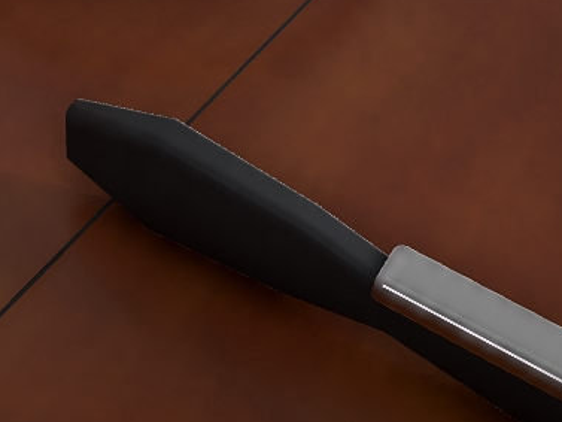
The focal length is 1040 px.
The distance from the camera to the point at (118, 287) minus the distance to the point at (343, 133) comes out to -34 mm.
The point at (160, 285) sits 206 mm from the camera.
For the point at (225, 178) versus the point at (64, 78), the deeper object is the point at (64, 78).
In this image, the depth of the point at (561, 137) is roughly 247 mm.
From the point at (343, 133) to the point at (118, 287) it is 66 mm.
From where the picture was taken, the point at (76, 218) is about 213 mm away.
